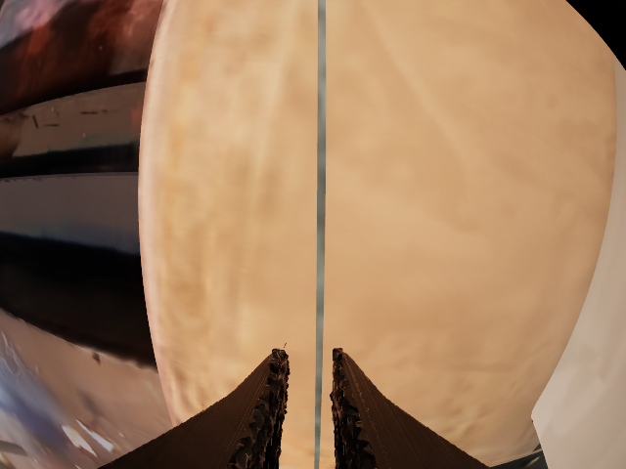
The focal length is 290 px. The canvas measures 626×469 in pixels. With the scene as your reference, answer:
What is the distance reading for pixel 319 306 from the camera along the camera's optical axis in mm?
93

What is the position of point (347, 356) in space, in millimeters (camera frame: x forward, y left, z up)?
(85, -11, -38)

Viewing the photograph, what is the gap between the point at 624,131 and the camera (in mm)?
71

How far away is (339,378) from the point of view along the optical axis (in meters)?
0.07

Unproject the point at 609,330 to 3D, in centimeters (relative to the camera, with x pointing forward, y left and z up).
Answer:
(7.3, -12.5, -4.1)

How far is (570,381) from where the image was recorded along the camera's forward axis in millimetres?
89

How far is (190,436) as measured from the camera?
3.9cm

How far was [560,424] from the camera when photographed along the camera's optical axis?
3.27 inches

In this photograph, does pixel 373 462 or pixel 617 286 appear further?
pixel 617 286

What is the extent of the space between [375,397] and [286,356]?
0.128 feet

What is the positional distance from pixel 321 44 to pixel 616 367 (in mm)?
162

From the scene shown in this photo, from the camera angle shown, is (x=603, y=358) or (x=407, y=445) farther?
(x=603, y=358)

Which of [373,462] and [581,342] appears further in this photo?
[581,342]

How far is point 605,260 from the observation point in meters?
0.08

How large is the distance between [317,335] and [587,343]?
0.410 feet

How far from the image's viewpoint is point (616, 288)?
0.07m

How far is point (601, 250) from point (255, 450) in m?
0.15
